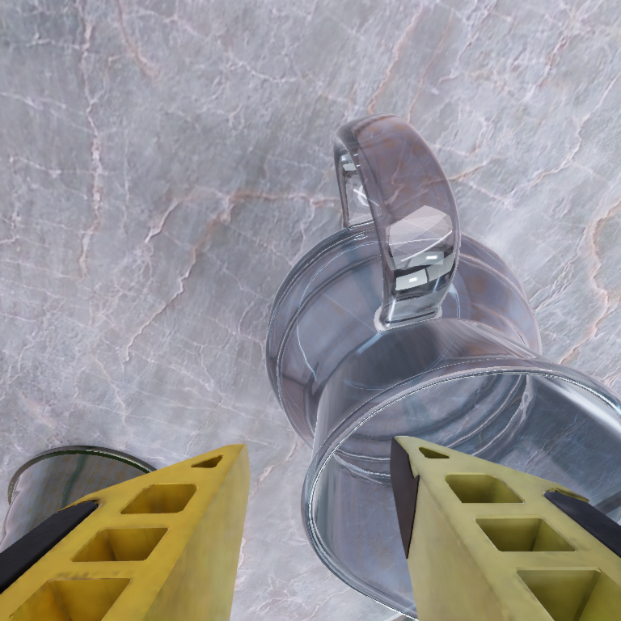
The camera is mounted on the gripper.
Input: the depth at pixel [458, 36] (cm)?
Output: 11.8 centimeters
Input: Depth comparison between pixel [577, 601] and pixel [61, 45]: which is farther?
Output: Pixel [61, 45]
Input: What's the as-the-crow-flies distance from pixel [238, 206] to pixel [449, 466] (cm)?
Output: 12.0 centimeters
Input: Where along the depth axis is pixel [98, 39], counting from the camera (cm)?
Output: 11.6 centimeters
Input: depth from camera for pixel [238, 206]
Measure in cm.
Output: 13.9 centimeters
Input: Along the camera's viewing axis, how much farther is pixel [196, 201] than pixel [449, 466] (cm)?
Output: 7.0 centimeters
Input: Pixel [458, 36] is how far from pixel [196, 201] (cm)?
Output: 11.6 centimeters
